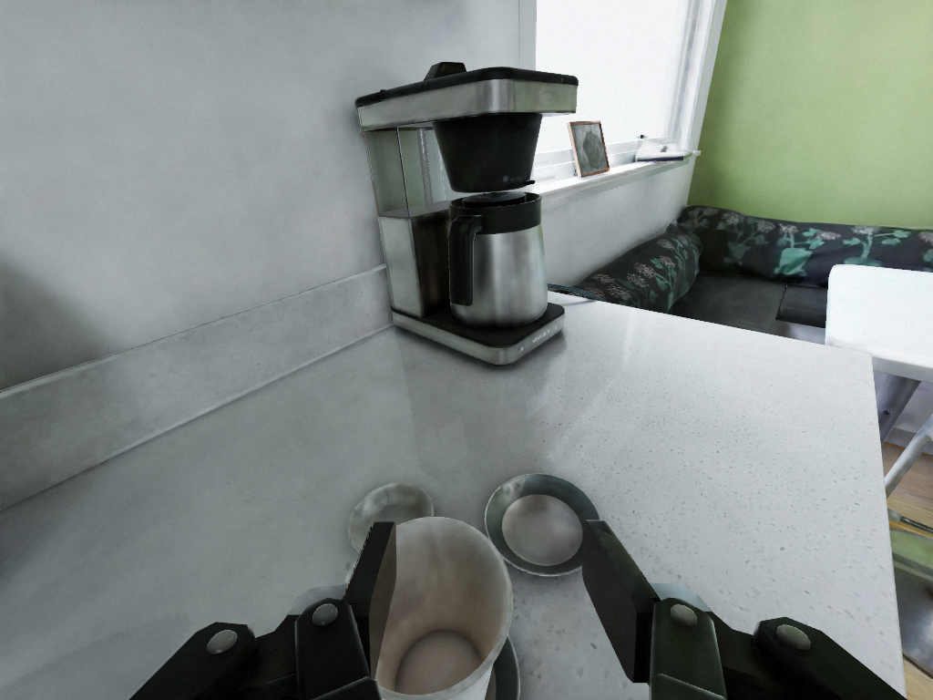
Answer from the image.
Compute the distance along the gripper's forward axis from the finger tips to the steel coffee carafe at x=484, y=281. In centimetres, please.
40.3
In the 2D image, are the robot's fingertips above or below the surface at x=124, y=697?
above
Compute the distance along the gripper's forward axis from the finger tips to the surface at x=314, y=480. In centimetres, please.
23.4
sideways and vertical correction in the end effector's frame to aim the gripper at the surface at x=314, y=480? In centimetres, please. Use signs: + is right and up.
[-15.8, -8.8]
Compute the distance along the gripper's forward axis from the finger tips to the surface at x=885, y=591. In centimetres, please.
11.0
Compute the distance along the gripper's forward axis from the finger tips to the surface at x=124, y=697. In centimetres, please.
8.3
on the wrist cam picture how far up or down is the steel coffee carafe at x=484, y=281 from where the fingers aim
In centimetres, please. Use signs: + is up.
+12.0
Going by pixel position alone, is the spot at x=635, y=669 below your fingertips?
yes
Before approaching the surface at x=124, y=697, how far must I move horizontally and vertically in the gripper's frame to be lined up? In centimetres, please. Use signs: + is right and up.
[-21.6, -15.6]
